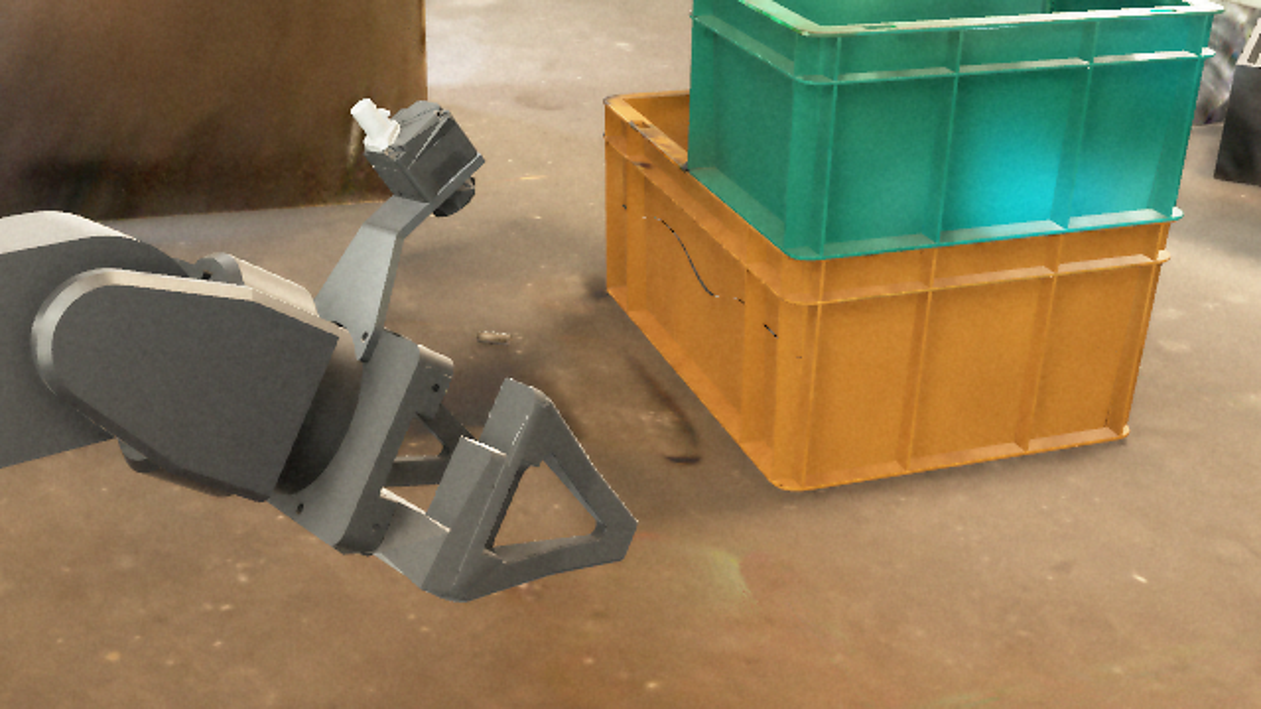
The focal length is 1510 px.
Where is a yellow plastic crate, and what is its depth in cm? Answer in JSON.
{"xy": [927, 341], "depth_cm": 104.7}
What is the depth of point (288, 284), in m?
0.46
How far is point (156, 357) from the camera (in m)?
0.41
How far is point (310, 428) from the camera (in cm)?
45.6
